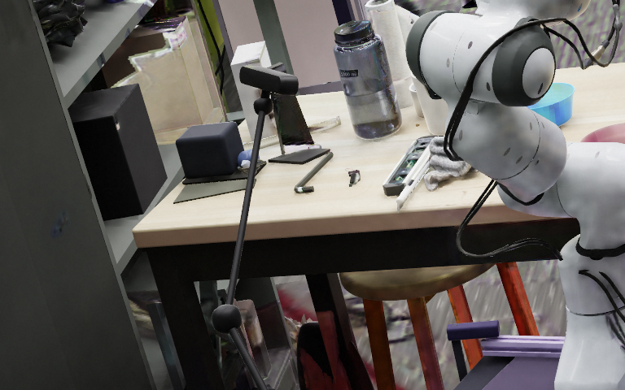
I want to know how far the dark grey hex key at (x=305, y=189) is from the camera. (Unit: m)
3.73 m
What's the grey water bottle at (x=364, y=107)'s width? (Unit: m)
0.09 m
From where this photo was taken, how far away is the flat grey sheet at (x=198, y=189)? (Unit: m)
3.88 m
longest dimension the grey water bottle at (x=364, y=107)
(Unit: m)
0.18 m
Camera-to-grey water bottle at (x=364, y=107) range? (Unit: m)
3.87 m
